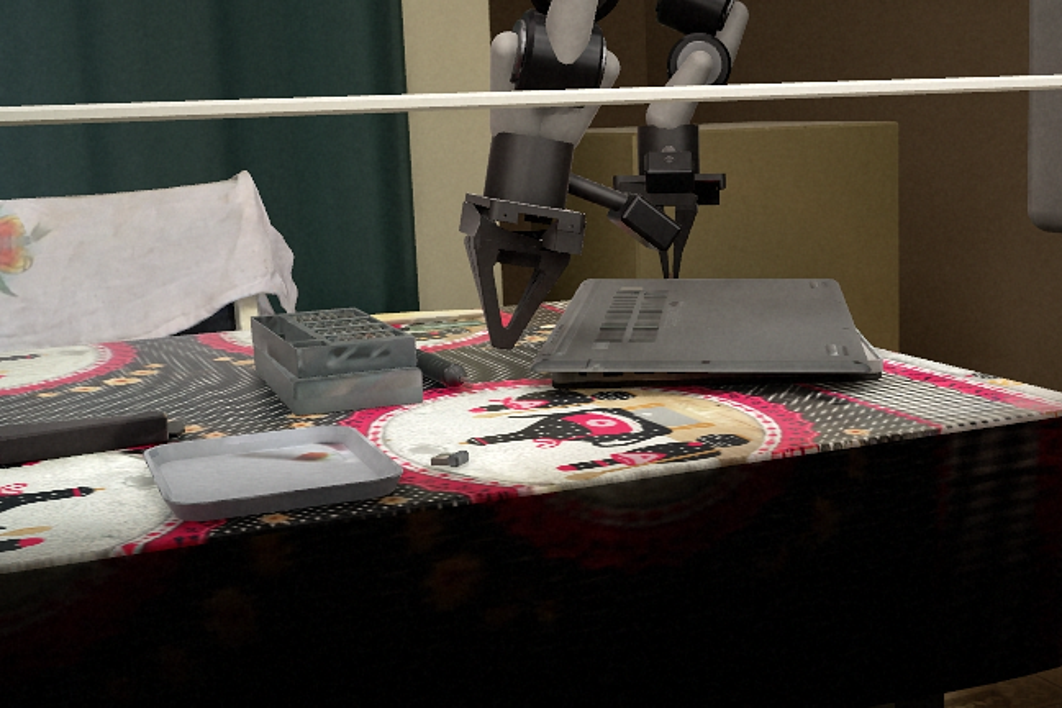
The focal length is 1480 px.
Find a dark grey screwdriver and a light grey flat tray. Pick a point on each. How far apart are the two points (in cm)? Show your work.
Dark grey screwdriver: at (431, 366), depth ≈ 109.2 cm
Light grey flat tray: at (246, 469), depth ≈ 84.0 cm
Offset across the image ≈ 9.1 cm
Depth offset = 109.2 - 84.0 = 25.2 cm
Straight-line distance = sqrt(offset across the image^2 + depth offset^2) = sqrt(9.1^2 + 25.2^2) = 26.8 cm
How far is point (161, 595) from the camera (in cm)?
71.7
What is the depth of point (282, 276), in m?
1.551
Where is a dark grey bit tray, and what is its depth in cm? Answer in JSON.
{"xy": [394, 349], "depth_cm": 101.7}
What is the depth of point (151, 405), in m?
1.048
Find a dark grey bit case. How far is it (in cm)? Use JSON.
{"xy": [405, 381], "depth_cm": 101.4}
